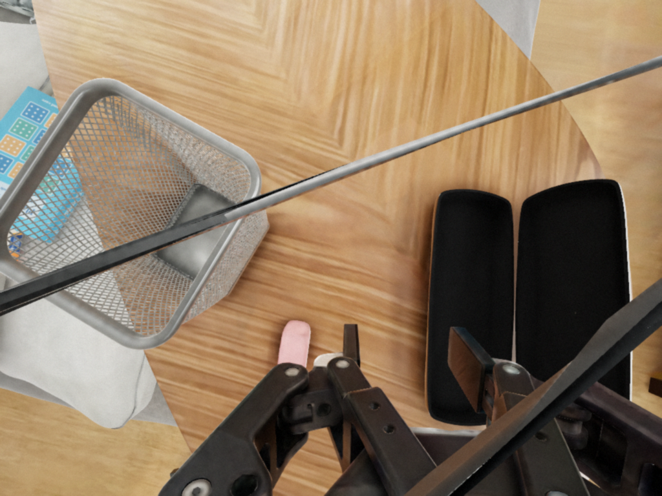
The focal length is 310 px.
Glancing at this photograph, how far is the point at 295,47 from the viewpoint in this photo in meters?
0.261

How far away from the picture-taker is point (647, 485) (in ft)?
0.284

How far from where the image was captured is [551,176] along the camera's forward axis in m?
0.249

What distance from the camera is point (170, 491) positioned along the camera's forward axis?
0.065 metres

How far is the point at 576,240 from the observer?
0.654ft

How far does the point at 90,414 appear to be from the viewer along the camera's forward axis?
55.6cm

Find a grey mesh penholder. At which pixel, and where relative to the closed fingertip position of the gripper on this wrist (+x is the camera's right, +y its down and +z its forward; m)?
[39, 166], offset (-0.170, -0.086, -0.022)

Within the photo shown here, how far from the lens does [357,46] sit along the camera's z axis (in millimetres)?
261

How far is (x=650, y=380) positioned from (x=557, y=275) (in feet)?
4.791

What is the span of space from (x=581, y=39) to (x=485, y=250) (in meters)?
1.563

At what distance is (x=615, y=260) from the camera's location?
179 millimetres

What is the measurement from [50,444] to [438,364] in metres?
1.741

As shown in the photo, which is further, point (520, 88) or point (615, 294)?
point (520, 88)

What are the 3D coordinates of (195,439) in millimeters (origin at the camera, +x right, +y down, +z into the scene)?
(-101, 142, 228)

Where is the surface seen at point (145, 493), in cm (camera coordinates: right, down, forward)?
(-73.3, 97.0, 121.5)

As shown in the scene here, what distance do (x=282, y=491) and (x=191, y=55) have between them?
0.353 m

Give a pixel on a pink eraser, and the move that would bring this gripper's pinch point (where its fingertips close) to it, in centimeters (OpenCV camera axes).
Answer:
[288,348], offset (-6.8, 2.4, 6.2)

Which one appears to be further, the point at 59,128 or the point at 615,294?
the point at 615,294

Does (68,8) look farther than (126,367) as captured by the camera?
No
